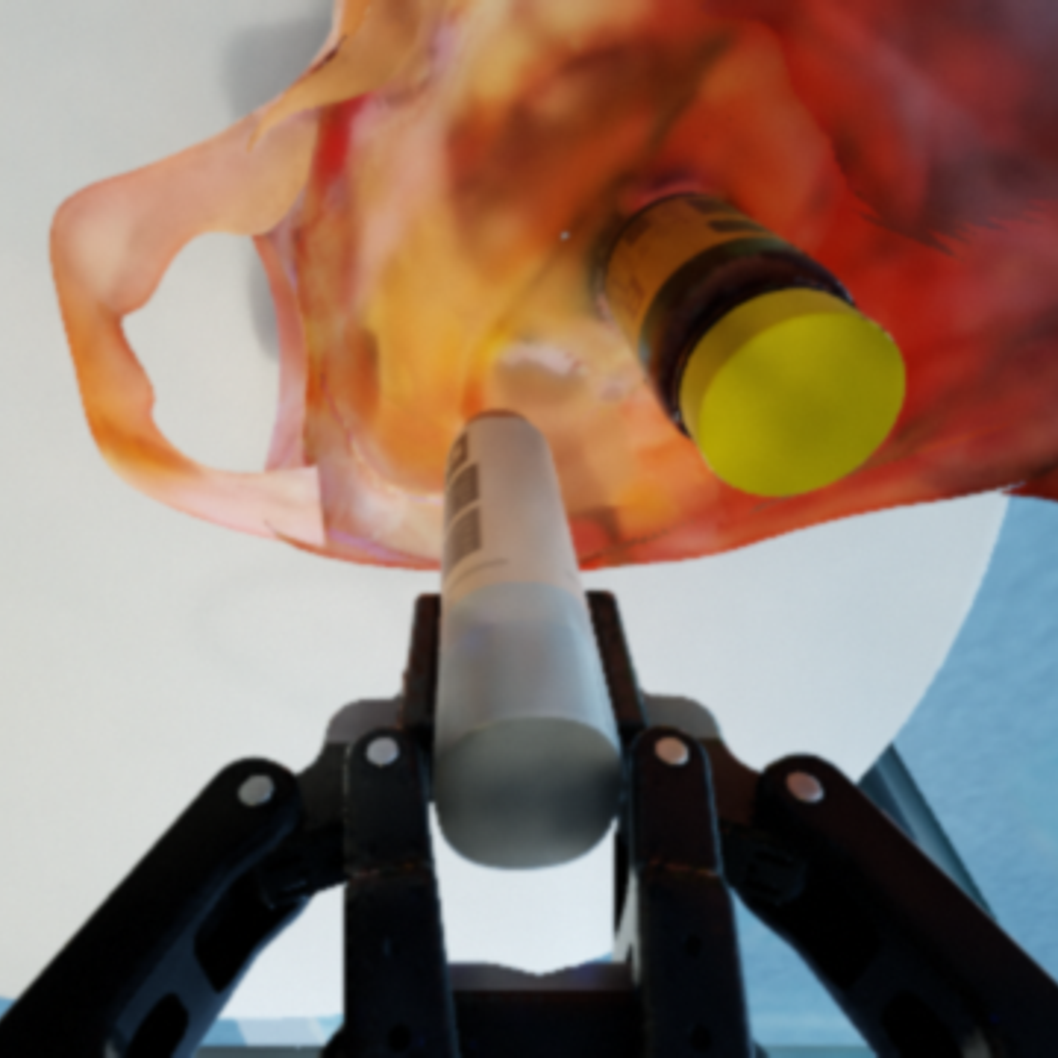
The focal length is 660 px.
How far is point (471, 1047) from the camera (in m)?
0.074
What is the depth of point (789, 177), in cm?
20.1
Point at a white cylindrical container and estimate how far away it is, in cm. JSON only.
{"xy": [495, 583], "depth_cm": 12.3}
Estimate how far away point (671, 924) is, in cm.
7.8
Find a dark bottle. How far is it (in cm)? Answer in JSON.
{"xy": [689, 265], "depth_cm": 15.2}
